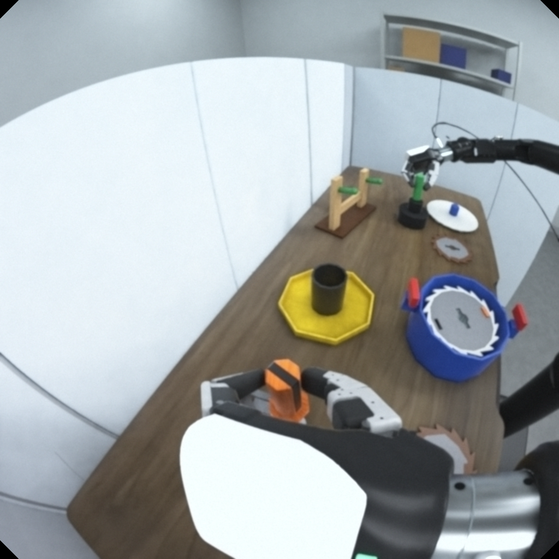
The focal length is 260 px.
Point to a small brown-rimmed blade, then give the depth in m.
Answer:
(441, 241), 0.626 m

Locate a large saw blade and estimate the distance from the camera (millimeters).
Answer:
(479, 326), 364 millimeters

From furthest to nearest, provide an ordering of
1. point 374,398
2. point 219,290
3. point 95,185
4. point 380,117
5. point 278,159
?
point 380,117 > point 278,159 > point 219,290 > point 95,185 > point 374,398

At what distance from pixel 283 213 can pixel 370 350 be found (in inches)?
15.88

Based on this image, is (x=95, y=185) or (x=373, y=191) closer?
(x=95, y=185)

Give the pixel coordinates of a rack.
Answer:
(345, 215)

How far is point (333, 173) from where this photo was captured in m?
0.92

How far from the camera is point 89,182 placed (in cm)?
22.0

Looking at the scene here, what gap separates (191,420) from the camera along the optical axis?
36.1cm

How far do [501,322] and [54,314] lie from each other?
2.210ft

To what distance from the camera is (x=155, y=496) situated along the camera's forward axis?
0.875 ft

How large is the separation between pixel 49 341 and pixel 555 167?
3.368ft

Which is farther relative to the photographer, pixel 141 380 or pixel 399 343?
pixel 399 343

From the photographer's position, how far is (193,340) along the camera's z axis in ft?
1.58

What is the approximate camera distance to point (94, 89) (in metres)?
0.18

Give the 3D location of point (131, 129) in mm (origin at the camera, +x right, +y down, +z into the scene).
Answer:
(-174, -176, 241)

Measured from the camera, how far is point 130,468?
0.969 feet

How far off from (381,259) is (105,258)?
0.56 metres

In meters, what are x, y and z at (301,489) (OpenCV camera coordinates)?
(0.007, 0.065, 0.064)

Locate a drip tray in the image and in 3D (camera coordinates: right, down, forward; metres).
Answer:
(325, 317), at (0.086, 0.072, 0.485)

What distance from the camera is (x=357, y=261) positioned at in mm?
596
